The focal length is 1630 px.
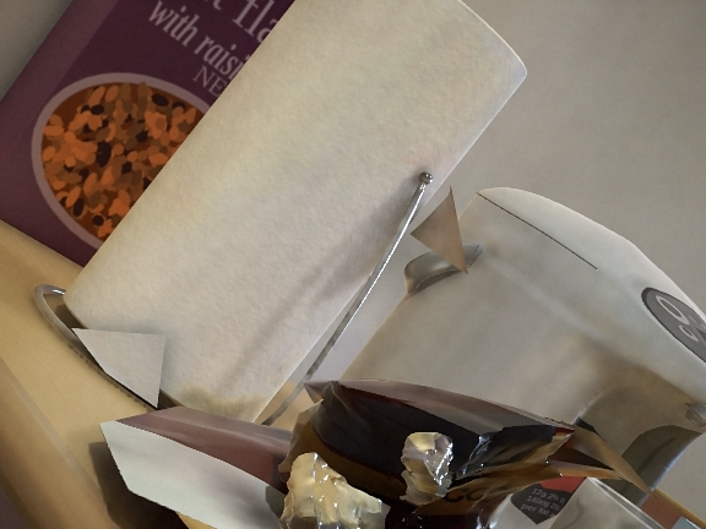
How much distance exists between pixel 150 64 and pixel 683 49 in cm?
56.8

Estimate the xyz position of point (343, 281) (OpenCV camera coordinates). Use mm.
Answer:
(-5, 10, 952)

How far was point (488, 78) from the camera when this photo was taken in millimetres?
943

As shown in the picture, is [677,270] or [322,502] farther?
[677,270]

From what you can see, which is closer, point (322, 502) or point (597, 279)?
point (322, 502)

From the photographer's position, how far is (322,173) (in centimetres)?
92.0

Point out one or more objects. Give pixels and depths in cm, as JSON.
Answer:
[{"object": "snack bag", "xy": [459, 441], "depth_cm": 66.6}, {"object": "paper towel holder", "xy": [424, 178], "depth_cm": 94.0}]

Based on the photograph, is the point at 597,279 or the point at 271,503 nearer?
the point at 271,503

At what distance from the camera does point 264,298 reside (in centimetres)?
92.5

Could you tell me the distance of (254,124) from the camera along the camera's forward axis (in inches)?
36.62

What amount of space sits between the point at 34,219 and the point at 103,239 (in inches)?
2.26

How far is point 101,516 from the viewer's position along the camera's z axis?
2.192 feet

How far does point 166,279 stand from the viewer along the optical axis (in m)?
0.922

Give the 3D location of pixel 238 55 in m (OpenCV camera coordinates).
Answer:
(-0.082, -0.150, 1.170)

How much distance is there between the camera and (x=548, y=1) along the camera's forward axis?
54.39 inches

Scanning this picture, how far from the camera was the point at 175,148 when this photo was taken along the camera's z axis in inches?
46.31

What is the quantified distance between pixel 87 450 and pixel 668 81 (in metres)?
0.894

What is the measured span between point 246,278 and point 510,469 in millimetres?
261
